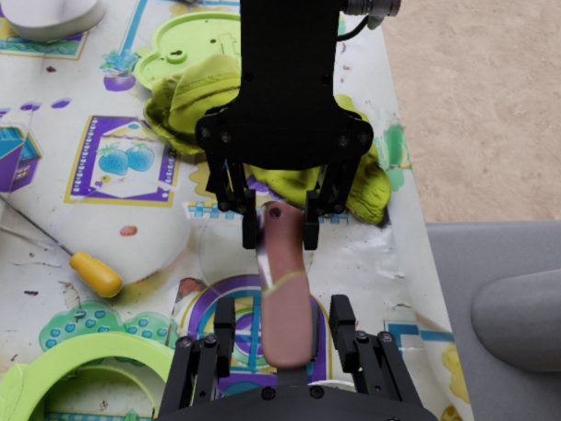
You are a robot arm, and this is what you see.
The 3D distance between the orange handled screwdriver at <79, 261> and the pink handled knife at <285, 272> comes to 23 cm.
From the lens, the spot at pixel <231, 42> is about 46 cm away.
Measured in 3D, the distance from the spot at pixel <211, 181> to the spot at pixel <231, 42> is 34 cm.
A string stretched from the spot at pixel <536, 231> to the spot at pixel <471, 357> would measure 33 cm.
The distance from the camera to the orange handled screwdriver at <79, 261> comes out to 33 cm.
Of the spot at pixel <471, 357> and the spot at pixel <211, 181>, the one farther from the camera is the spot at pixel <471, 357>.
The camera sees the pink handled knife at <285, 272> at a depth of 20 cm.
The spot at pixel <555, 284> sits 58 cm from the camera.
